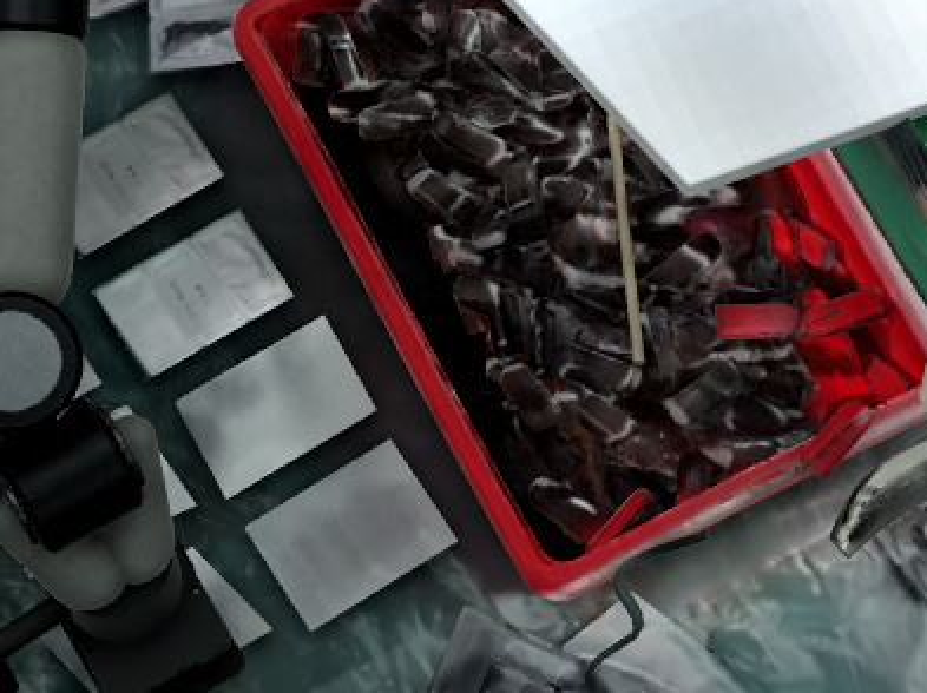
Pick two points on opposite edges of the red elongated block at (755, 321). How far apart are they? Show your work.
Actual size ≈ 4.4 cm
Edges: (715, 321), (799, 321)
Size in pixels = 799 − 715 = 84 px
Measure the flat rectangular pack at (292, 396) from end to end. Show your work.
Actual size ≈ 9.1 cm
Edges: (200, 450), (351, 363)
Size in pixels = √((351 − 200)² + (450 − 363)²) = 174 px
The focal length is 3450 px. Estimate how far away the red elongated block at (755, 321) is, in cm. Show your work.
Depth = focal length × actual size ÷ size in pixels = 3450 × 4.4 ÷ 84 = 180.7 cm
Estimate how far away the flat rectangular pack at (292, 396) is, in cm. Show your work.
Depth = focal length × actual size ÷ size in pixels = 3450 × 9.1 ÷ 174 = 180.4 cm
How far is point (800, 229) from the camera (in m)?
1.84
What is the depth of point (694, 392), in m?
1.79
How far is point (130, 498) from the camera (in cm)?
156.6
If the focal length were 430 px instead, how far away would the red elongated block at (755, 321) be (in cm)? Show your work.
Depth = focal length × actual size ÷ size in pixels = 430 × 4.4 ÷ 84 = 22.5 cm
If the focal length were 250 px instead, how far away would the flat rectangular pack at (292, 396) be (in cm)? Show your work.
Depth = focal length × actual size ÷ size in pixels = 250 × 9.1 ÷ 174 = 13.1 cm
